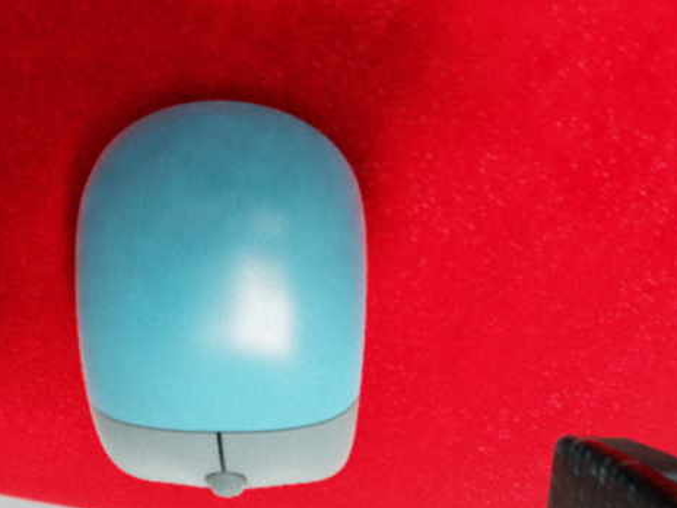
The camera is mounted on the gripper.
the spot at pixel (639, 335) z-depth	164 mm
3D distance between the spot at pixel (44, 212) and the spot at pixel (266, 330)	61 mm
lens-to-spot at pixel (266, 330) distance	106 mm
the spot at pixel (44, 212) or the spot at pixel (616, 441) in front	the spot at pixel (616, 441)
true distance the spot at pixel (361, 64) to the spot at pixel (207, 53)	29 mm
